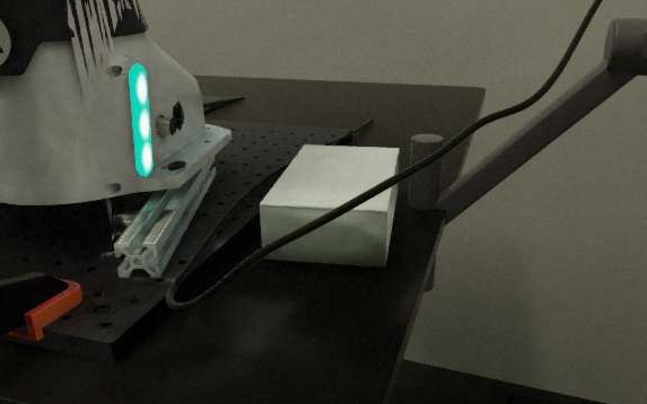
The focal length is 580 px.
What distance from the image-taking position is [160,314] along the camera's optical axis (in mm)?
331

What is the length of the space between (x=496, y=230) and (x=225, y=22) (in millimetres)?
904

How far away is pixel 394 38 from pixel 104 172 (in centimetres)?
112.4

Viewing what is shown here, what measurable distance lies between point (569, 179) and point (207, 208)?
1136 millimetres

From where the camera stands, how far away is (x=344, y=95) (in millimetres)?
965

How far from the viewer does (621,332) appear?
1.451 metres

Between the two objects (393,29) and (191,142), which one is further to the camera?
(393,29)

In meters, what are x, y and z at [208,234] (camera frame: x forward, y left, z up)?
(0.414, 0.083, -0.023)

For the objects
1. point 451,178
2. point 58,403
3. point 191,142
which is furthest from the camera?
point 451,178

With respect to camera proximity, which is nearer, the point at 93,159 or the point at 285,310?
the point at 285,310

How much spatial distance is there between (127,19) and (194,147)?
12.3 centimetres

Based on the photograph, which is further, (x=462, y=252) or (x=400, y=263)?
(x=462, y=252)

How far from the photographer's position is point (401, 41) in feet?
4.599

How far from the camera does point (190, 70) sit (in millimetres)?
1644

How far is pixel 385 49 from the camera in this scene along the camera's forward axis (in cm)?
142.2

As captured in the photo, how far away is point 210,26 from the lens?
61.96 inches

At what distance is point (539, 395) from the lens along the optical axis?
1564 millimetres

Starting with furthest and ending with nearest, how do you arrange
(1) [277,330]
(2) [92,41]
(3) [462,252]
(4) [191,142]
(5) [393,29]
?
(3) [462,252] > (5) [393,29] > (4) [191,142] > (2) [92,41] > (1) [277,330]

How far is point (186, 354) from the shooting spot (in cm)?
30.2

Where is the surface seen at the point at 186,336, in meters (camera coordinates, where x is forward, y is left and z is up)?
(0.318, 0.076, -0.075)

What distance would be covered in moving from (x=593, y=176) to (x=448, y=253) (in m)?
0.407

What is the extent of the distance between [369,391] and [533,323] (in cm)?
138.5

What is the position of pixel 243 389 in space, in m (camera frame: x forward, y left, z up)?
(0.276, 0.039, -0.090)
